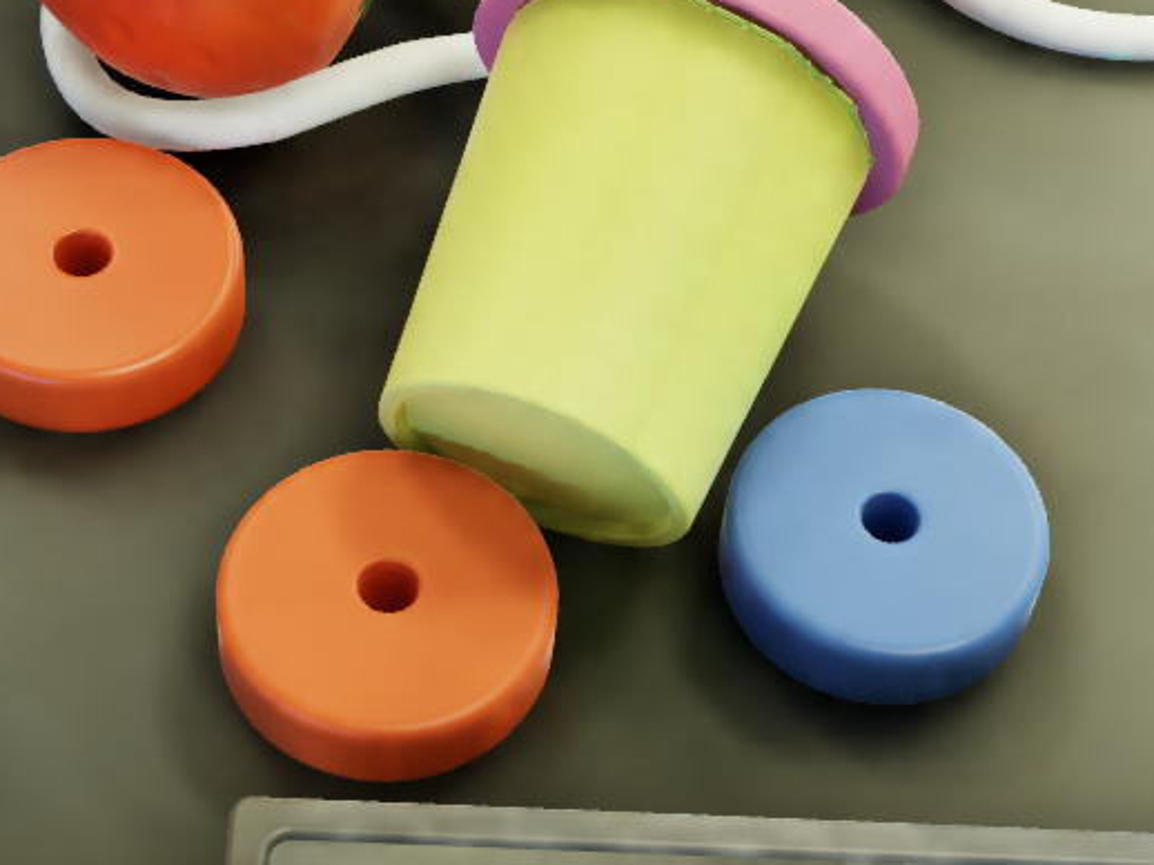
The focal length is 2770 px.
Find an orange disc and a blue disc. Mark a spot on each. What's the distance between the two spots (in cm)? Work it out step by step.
Orange disc: pixel (422, 640), depth ≈ 29.1 cm
Blue disc: pixel (945, 525), depth ≈ 30.7 cm
Gap in the image plane ≈ 5.7 cm
Depth gap = 30.7 − 29.1 = 1.6 cm
Distance = √(gap in the image plane² + depth gap²) = √(5.7² + 1.6²) = 5.9 cm
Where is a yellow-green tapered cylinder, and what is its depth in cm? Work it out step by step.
Location: (624, 172)
Edge pixels: (456, 178), (781, 343)
Apparent size = √((781 − 456)² + (343 − 178)²) = 364 px
True size ≈ 4.0 cm
Depth = focal length × true size ÷ apparent size = 2770 × 4.0 ÷ 364 = 30.4 cm
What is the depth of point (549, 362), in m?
0.288
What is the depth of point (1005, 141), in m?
0.357
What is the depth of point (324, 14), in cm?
32.3
